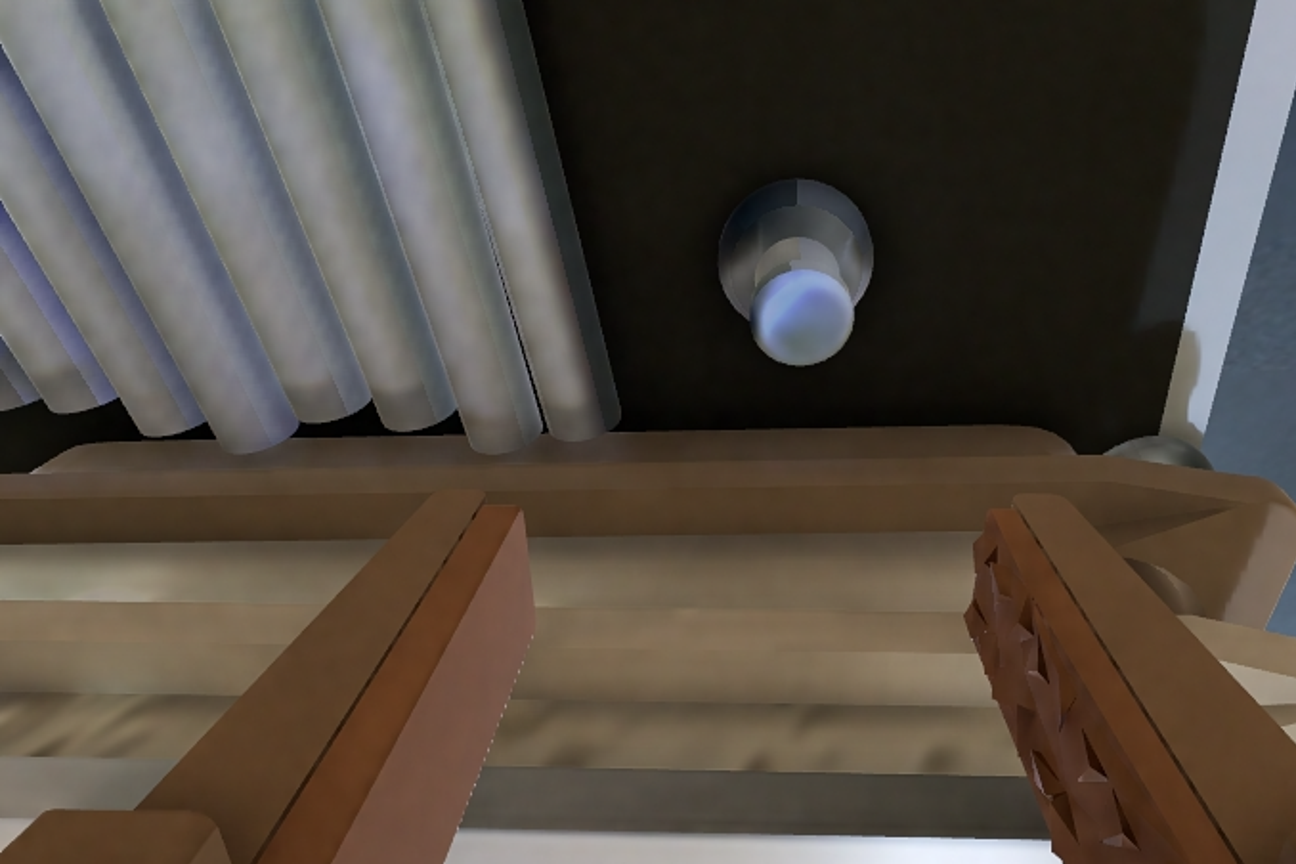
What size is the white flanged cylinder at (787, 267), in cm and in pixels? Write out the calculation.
Actual size: about 3.3 cm
Edge pixels: (719, 245), (863, 293)
Size in pixels = sqrt((863 - 719)^2 + (293 - 245)^2) = 152 px
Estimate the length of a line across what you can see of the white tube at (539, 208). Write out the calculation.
Actual size: about 1.7 cm
Edge pixels: (486, 225), (569, 200)
Size in pixels = sqrt((569 - 486)^2 + (225 - 200)^2) = 87 px
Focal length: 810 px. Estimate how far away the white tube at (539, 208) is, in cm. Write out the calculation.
Distance from the camera = focal length * actual size / size in pixels = 810 * 1.7 / 87 = 15.8 cm
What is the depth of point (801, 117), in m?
0.16
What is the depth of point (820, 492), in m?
0.15
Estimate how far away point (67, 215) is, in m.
0.16
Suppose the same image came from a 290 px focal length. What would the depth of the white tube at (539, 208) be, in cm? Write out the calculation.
Distance from the camera = focal length * actual size / size in pixels = 290 * 1.7 / 87 = 5.7 cm
